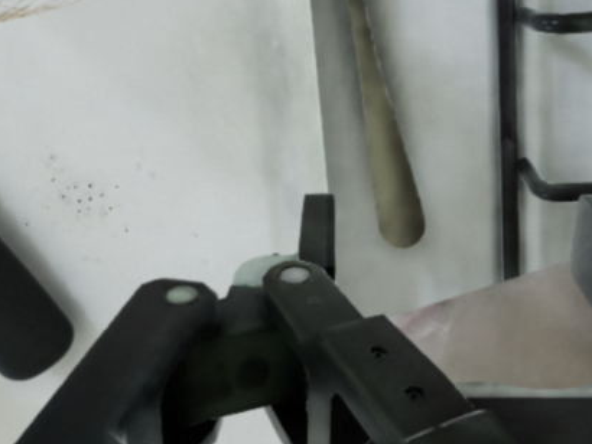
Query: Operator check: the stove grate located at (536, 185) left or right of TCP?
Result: right
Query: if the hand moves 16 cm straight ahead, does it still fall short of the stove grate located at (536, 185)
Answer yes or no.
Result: no
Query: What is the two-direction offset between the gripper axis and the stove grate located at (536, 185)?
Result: right: 4.3 cm, then down: 1.8 cm
